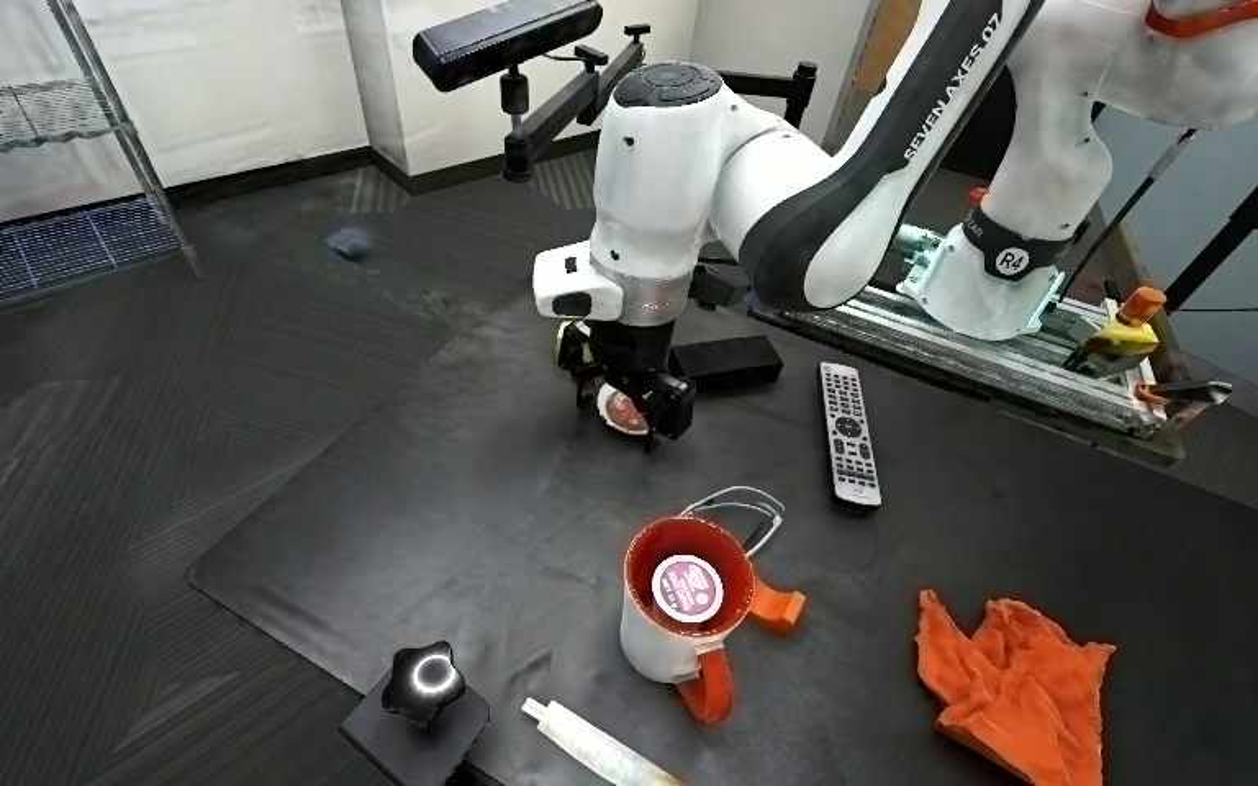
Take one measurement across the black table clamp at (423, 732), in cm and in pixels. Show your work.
Physical size ~ 7.9 cm
Edge pixels: (387, 779), (465, 679)
Apparent size = sqrt((465 - 387)**2 + (779 - 679)**2) = 127 px
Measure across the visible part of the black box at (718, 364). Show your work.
Physical size ~ 13.2 cm
Edge pixels: (670, 371), (779, 357)
Apparent size = sqrt((779 - 670)**2 + (371 - 357)**2) = 110 px
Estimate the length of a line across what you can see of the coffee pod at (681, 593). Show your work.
Physical size ~ 4.9 cm
Edge pixels: (653, 593), (722, 593)
Apparent size = 722 - 653 = 69 px
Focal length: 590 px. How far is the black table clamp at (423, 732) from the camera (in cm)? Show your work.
Distance = focal length * physical size / apparent size = 590 * 7.9 / 127 = 36.7 cm
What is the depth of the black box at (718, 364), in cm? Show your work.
Distance = focal length * physical size / apparent size = 590 * 13.2 / 110 = 70.8 cm
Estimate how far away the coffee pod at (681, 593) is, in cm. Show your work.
Distance = focal length * physical size / apparent size = 590 * 4.9 / 69 = 41.9 cm
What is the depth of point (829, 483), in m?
0.596
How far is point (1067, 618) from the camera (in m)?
0.536
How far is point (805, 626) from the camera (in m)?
0.502
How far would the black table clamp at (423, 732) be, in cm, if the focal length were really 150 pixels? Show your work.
Distance = focal length * physical size / apparent size = 150 * 7.9 / 127 = 9.3 cm
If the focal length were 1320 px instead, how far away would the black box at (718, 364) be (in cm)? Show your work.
Distance = focal length * physical size / apparent size = 1320 * 13.2 / 110 = 158.4 cm
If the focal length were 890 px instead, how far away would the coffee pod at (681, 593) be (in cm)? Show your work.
Distance = focal length * physical size / apparent size = 890 * 4.9 / 69 = 63.2 cm
